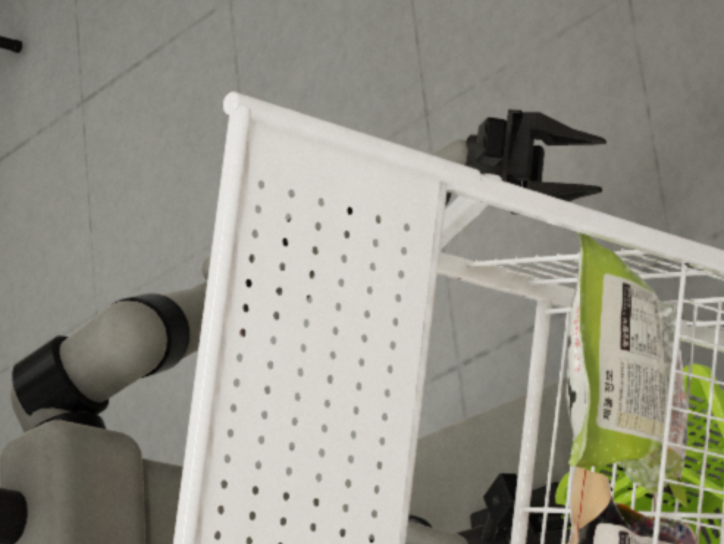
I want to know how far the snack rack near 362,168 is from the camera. 1.75 m
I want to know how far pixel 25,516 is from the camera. 2.79 m
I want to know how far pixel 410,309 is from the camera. 1.77 m
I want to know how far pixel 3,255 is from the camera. 4.57 m
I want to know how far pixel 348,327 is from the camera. 1.73 m
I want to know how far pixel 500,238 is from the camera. 3.63 m
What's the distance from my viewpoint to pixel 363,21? 3.95 m
